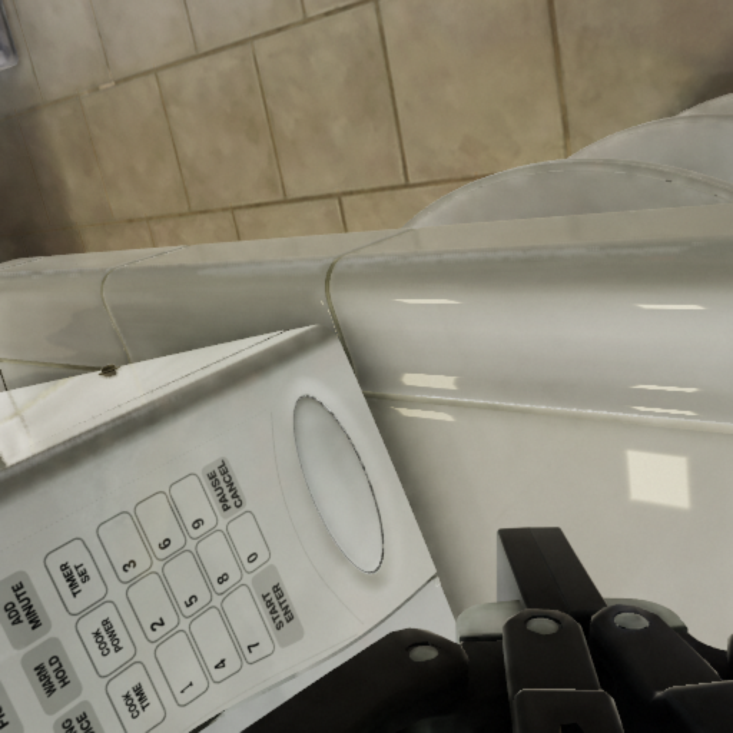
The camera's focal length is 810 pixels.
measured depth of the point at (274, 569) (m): 0.248
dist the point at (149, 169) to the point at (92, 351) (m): 1.514
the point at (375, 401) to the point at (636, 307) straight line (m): 0.117
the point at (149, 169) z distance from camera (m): 1.848
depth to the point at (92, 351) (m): 0.440
